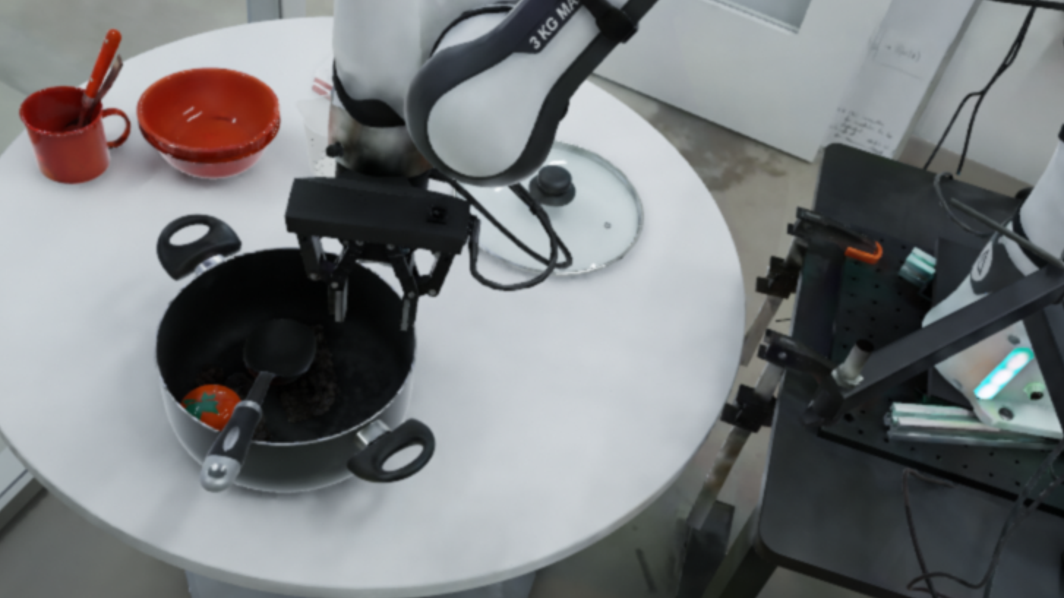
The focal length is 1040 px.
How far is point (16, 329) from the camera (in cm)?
108.0
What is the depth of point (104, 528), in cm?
97.7
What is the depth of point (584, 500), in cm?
107.2
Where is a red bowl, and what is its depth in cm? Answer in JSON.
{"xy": [240, 103], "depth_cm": 130.9}
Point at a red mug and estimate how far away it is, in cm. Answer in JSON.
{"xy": [66, 164], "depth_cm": 119.5}
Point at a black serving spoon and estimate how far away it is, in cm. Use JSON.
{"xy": [280, 363], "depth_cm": 109.9}
